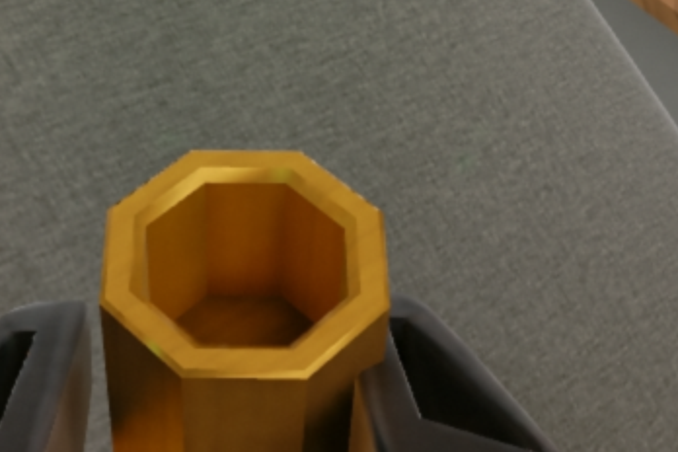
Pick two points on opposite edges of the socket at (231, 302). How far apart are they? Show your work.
Physical span ≈ 1.5 cm
Edges: (99, 302), (389, 302)
Apparent span = 389 − 99 = 290 px
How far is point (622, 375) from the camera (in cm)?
53.5
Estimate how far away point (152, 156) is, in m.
0.446
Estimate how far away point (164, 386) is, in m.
0.081
